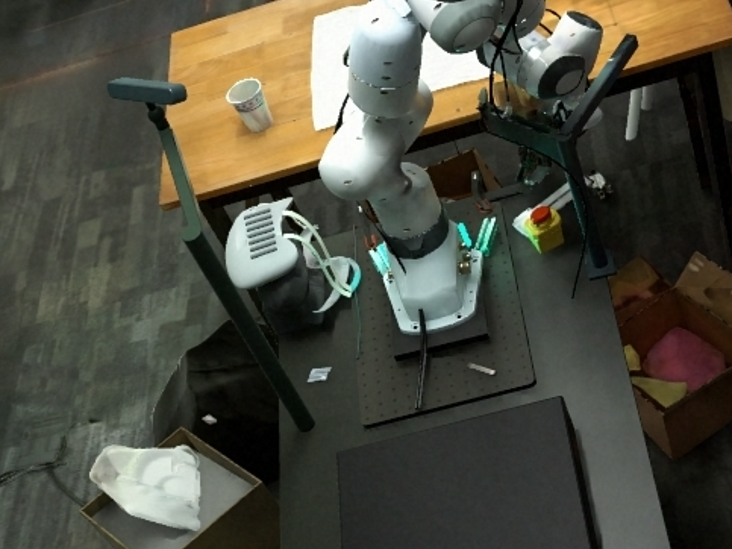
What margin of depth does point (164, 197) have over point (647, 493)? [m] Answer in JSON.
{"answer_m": 0.75}

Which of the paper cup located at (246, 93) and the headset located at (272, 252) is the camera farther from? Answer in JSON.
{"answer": "paper cup"}

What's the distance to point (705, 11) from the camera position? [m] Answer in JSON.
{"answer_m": 2.68}

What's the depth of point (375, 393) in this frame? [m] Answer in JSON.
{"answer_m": 2.39}

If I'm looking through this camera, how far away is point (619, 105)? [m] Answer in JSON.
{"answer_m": 3.87}

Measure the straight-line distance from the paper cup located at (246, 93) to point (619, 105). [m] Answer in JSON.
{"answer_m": 1.39}

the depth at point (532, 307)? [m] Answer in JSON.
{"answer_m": 2.42}

